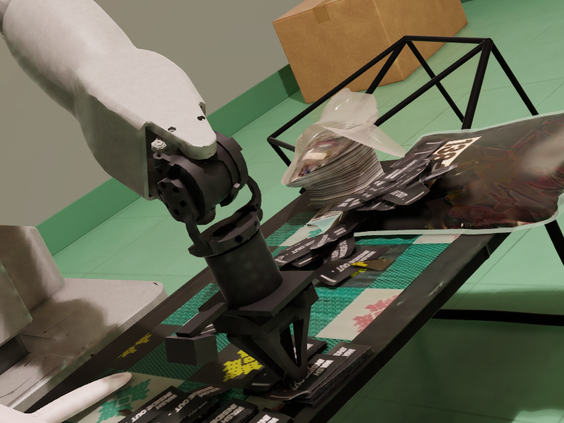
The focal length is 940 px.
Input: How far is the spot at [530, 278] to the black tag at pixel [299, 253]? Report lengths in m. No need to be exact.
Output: The distance is about 0.5 m.
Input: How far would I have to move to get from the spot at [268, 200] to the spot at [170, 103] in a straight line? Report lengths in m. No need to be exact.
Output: About 1.5 m.
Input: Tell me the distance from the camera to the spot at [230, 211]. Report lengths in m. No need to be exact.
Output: The camera is 2.4 m from the spot at [230, 211].
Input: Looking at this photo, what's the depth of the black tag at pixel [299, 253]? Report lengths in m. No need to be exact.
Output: Approximately 1.2 m.
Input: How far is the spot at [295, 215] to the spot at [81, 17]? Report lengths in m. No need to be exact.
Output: Approximately 0.5 m.
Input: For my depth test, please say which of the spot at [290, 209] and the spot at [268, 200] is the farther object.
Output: The spot at [268, 200] lies farther out.
